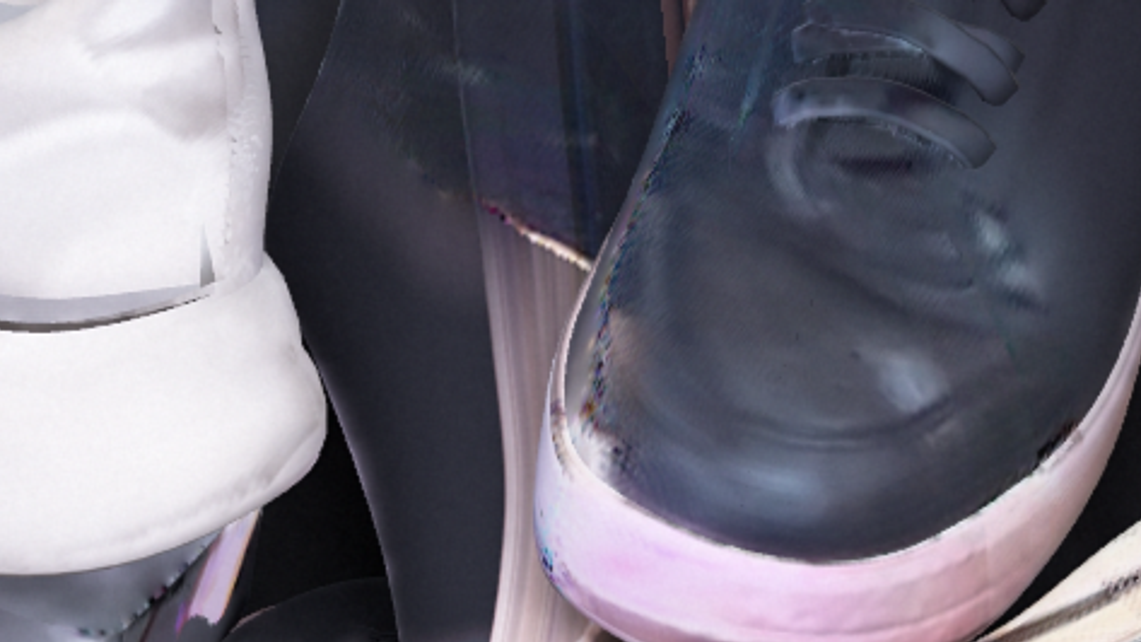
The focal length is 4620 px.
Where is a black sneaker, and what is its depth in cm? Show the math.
Location: (782, 428)
Edge pixels: (586, 277), (1138, 369)
Apparent size = √((1138 − 586)² + (369 − 277)²) = 560 px
Real size ≈ 10.0 cm
Distance from the camera = focal length × real size / apparent size = 4620 × 10.0 / 560 = 82.5 cm
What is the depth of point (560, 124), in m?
0.86
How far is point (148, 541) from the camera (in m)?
0.70
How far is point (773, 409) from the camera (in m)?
0.78
